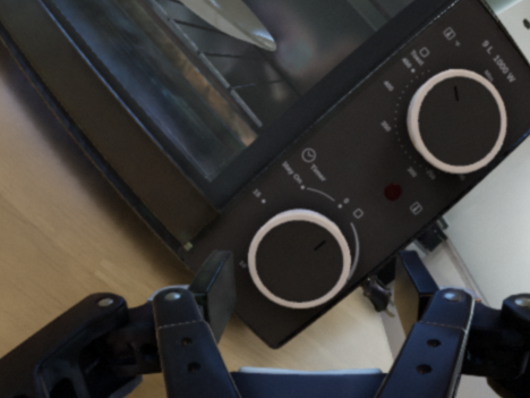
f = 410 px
How far is the spot at pixel column 40, row 159 displaced sideways from the gripper fingers? Round it.
left 0.14 m
Q: Based on the wrist camera image, which vertical direction must the end effector shift to point directly at the black toaster oven at pixel column 311, row 14?
up
Report fingertip-to-spot at pixel column 13, row 73 range. Round it.
0.21 m
Whether the spot at pixel column 76, row 123 is to the gripper's right. Answer yes or no.
no
